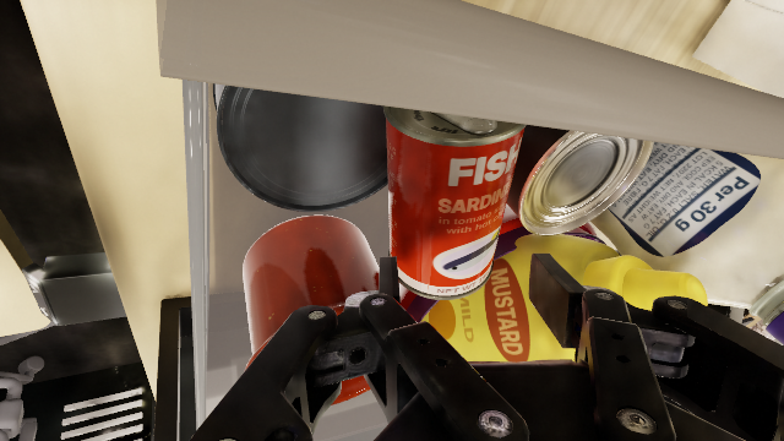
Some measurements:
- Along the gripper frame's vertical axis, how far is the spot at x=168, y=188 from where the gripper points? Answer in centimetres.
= up by 2.9
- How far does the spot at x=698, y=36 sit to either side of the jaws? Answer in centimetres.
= right by 17.5
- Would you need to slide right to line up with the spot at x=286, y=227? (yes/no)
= no
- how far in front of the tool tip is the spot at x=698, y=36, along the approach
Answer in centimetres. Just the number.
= 12.6
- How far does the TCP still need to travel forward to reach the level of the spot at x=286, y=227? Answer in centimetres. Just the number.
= 5.4
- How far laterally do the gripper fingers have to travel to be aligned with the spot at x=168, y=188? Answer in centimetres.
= left by 14.5
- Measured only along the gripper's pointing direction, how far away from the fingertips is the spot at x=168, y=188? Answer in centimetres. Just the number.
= 4.2
